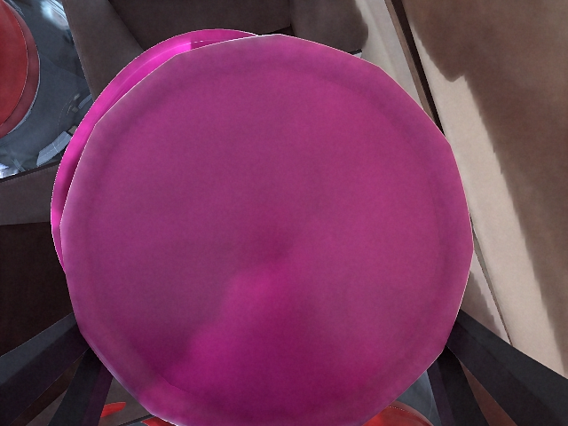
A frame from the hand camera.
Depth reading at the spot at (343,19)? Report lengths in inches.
9.9
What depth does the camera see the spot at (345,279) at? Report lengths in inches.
3.4
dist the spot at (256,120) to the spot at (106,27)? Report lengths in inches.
10.5
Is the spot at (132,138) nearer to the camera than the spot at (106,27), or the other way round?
spot at (132,138)
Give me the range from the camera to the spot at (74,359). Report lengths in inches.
3.5
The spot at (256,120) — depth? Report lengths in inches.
3.4
